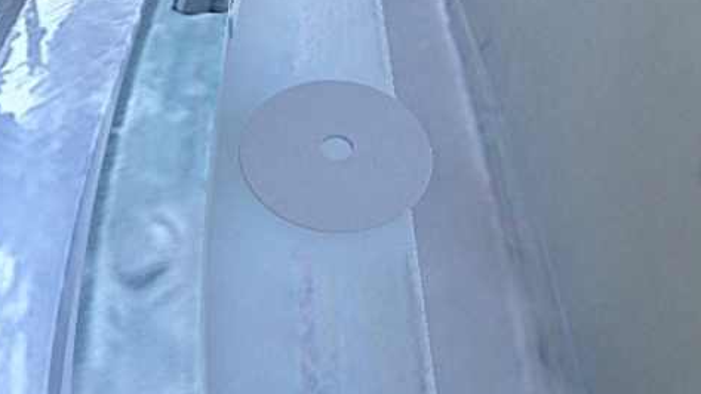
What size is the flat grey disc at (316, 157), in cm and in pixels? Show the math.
True span ≈ 9.4 cm
Edge pixels: (238, 157), (431, 157)
Apparent span = 431 - 238 = 193 px
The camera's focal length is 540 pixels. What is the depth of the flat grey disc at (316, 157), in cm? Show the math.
Distance = focal length * true span / apparent span = 540 * 9.4 / 193 = 26.3 cm
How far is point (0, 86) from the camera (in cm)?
24.4
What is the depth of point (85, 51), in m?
0.266
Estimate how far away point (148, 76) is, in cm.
23.8
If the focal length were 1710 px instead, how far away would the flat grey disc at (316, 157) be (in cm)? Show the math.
Distance = focal length * true span / apparent span = 1710 * 9.4 / 193 = 83.3 cm
